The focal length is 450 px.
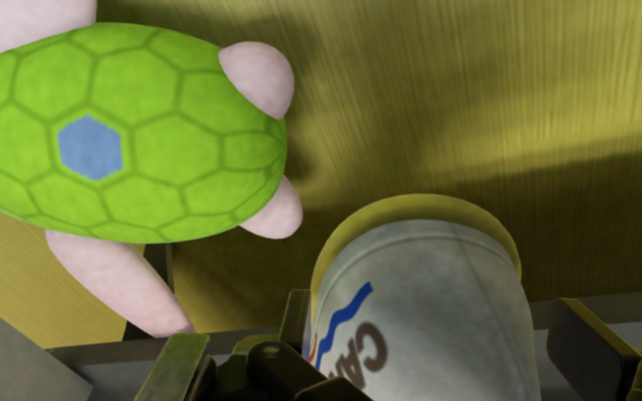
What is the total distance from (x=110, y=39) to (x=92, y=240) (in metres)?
0.099

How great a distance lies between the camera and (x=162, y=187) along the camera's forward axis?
19.3 cm

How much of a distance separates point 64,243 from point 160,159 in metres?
0.086

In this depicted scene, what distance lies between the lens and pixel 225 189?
202 millimetres

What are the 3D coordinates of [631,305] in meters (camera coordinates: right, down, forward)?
(0.129, 0.044, 0.188)

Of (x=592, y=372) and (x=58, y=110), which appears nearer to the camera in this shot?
(x=592, y=372)

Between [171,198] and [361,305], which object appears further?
[171,198]

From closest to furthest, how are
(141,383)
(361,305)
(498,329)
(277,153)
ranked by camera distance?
(498,329) → (361,305) → (277,153) → (141,383)

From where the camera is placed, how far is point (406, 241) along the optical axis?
13.8 cm

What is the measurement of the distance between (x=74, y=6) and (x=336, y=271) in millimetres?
162

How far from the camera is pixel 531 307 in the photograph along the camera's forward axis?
0.659ft

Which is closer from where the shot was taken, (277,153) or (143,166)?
(143,166)

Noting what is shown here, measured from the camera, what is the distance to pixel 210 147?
0.191m

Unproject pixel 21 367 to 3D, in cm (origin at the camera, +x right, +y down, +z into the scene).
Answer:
(-15.5, 8.7, 23.2)

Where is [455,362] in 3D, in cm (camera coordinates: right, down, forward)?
(3.5, 4.3, 11.9)

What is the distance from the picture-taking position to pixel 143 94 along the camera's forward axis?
18.3 cm

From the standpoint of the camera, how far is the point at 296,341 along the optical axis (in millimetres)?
118

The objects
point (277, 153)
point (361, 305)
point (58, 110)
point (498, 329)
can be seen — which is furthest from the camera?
point (277, 153)

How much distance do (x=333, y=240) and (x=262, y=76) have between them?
8.3 cm

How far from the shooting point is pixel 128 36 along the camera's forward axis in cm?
19.4

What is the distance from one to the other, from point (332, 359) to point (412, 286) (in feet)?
0.147

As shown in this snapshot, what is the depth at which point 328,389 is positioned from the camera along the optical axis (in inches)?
3.51
